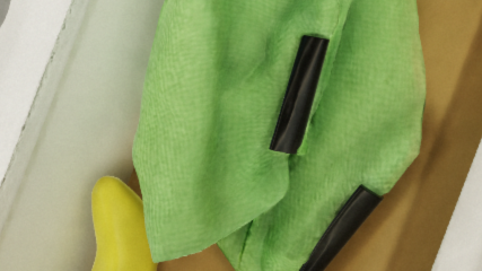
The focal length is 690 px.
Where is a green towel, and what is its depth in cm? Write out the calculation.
Location: (283, 22)
Edge pixels: (150, 55), (425, 72)
Size in the image = sqrt((425 - 150)^2 + (72 - 55)^2) = 276 px
Real size ≈ 11.2 cm
Distance from the camera = focal length * real size / size in the image = 690 * 11.2 / 276 = 28.0 cm
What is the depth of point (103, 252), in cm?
31.5
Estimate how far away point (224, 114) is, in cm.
28.5
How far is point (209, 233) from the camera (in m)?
0.28
